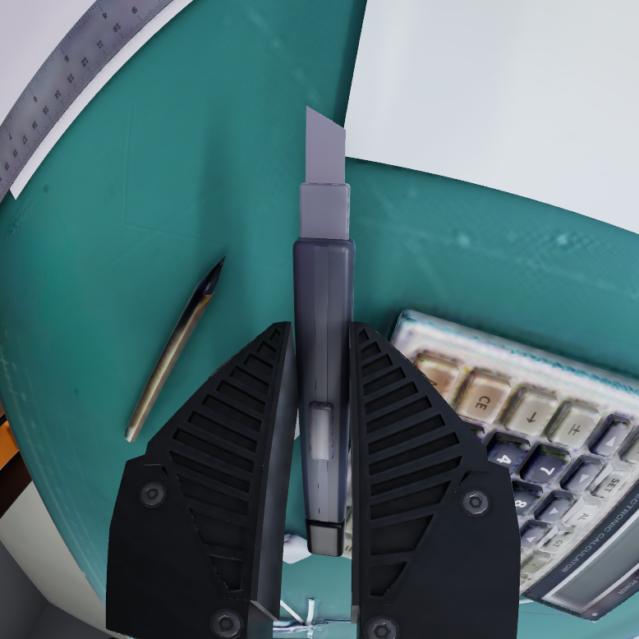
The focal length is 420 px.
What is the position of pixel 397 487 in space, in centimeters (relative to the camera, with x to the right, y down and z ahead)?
(1.4, 3.0, 6.9)

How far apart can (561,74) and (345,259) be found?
98 mm

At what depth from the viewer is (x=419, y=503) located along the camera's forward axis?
67mm

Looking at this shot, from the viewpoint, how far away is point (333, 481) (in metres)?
0.128

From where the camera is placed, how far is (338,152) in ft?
0.289

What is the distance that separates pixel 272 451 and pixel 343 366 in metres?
0.037

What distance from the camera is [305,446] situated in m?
0.123

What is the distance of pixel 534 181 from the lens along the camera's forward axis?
121 millimetres

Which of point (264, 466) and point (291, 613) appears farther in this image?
point (291, 613)

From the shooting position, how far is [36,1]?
0.116m

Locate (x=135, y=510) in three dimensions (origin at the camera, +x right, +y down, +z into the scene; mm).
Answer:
(-34, 35, 66)

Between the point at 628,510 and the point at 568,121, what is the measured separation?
0.179 meters

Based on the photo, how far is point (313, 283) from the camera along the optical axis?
0.099 m

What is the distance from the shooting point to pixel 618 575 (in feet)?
0.521

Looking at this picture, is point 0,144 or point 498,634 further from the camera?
point 0,144

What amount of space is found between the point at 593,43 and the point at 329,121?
0.100 metres

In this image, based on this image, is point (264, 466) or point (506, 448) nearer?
point (264, 466)
